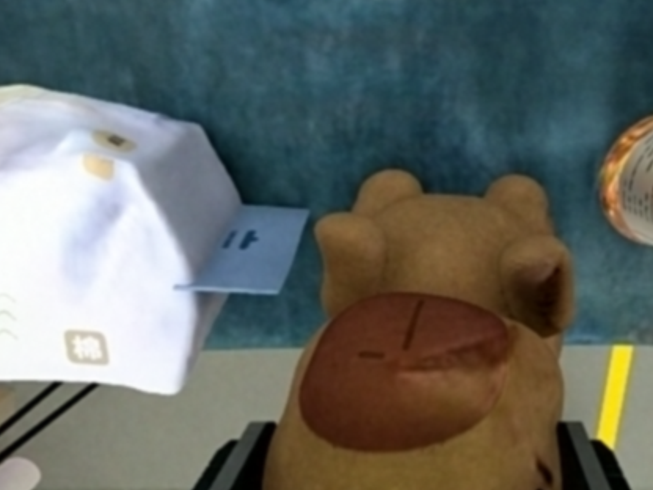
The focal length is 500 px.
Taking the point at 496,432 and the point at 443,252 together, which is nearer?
the point at 496,432

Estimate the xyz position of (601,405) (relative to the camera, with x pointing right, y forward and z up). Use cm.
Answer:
(65.7, 103.9, -38.3)

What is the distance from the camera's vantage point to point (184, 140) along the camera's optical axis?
251 millimetres

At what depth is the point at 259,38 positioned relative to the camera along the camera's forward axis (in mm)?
271

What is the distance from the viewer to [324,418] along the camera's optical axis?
127 mm

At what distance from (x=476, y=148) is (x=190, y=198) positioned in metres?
0.141

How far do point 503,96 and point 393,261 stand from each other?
0.395ft

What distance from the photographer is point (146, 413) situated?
1.309 m

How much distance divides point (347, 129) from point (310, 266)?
0.264 ft

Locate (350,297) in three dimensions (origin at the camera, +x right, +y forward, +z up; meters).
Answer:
(0.012, 0.182, -0.020)

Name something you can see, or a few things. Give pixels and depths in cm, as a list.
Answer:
- white tissue pack (146,236): 19.1 cm

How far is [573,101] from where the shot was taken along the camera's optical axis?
0.240 meters

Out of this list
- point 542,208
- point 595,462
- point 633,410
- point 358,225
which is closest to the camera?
point 595,462

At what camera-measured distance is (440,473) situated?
11.2 centimetres

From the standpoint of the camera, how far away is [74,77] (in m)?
0.299

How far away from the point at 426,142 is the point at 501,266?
0.120 m

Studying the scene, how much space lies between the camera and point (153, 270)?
0.192 metres

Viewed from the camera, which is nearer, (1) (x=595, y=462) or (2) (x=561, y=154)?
(1) (x=595, y=462)
